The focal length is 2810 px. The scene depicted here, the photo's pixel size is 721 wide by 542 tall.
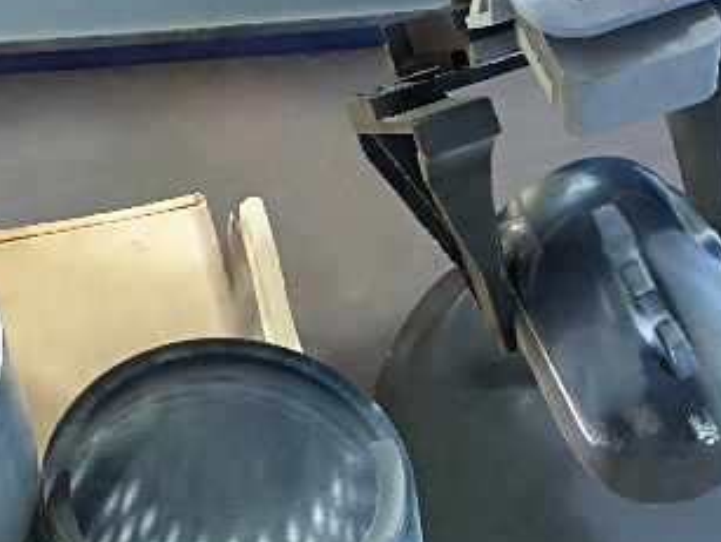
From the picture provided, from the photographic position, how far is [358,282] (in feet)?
3.093

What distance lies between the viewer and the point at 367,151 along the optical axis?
81.5cm

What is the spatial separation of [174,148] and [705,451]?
0.283 metres

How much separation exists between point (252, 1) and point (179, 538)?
1.144 feet

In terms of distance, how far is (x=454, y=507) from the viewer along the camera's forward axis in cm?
87.7

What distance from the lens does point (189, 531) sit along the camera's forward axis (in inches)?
27.48

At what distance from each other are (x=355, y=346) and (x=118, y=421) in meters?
0.215

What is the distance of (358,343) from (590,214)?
140 mm

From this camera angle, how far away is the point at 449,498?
87.9cm

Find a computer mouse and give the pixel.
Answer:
(705, 360)

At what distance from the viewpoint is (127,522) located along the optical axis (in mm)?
701

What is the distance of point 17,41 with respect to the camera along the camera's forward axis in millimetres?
1004

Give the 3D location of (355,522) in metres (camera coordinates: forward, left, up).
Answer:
(0.695, 0.001, -0.062)

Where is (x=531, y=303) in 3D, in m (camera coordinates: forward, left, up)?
(0.799, -0.049, -0.009)

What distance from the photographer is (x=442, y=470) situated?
88.7 cm
